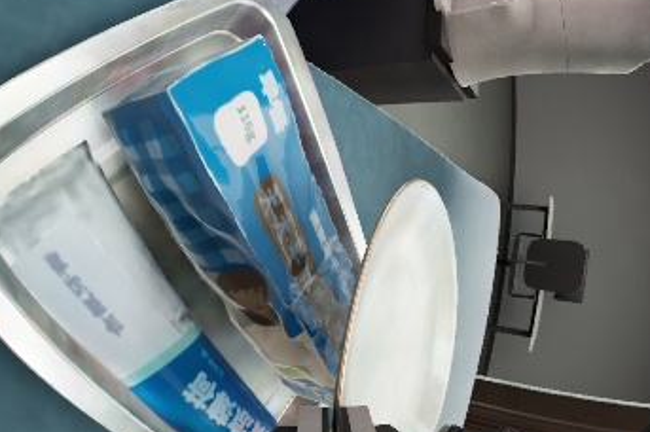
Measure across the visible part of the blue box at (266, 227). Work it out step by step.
Actual span ≈ 6.2 cm
Edge pixels: (194, 267), (322, 197)
Span in pixels = √((322 - 194)² + (267 - 197)²) = 146 px
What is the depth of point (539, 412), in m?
1.161
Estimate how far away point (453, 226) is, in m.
0.489
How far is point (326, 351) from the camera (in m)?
0.176
